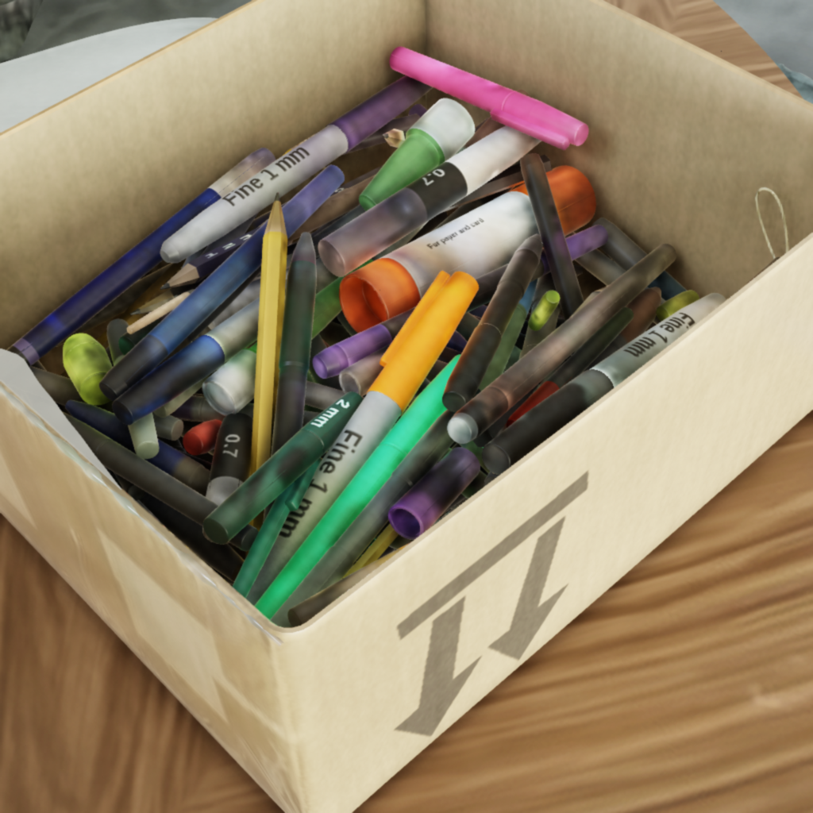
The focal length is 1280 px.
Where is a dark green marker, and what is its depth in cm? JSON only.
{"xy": [277, 482], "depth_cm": 35.6}
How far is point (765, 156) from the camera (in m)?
0.403
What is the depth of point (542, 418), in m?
0.352
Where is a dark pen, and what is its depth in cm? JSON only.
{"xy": [626, 287], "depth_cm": 42.1}
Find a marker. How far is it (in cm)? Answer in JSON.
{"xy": [165, 379], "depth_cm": 38.3}
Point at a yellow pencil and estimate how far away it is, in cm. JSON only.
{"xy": [263, 360], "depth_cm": 39.3}
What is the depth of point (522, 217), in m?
0.447
